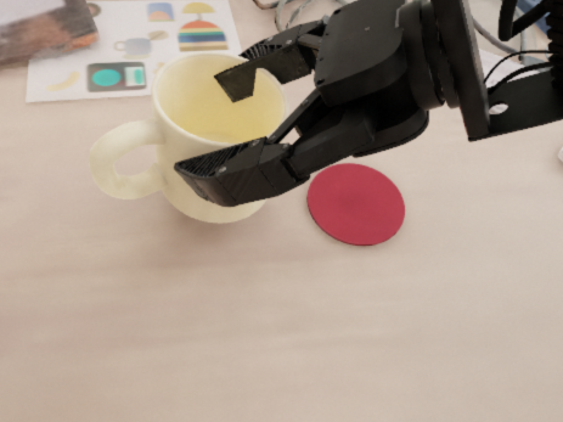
estimated width of the red round coaster	91mm
the red round coaster depth from viewpoint	413mm
